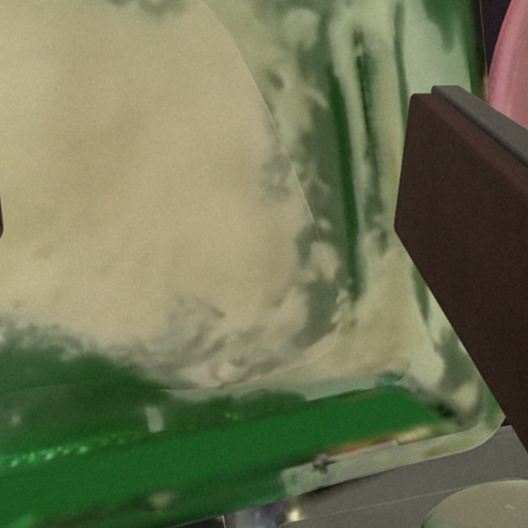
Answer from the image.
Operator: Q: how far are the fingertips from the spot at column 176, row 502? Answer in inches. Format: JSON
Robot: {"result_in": 5.6}
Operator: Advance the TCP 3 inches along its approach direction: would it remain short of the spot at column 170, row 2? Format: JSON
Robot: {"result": true}
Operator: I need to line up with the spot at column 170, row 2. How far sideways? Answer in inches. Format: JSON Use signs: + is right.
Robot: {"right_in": -0.3}
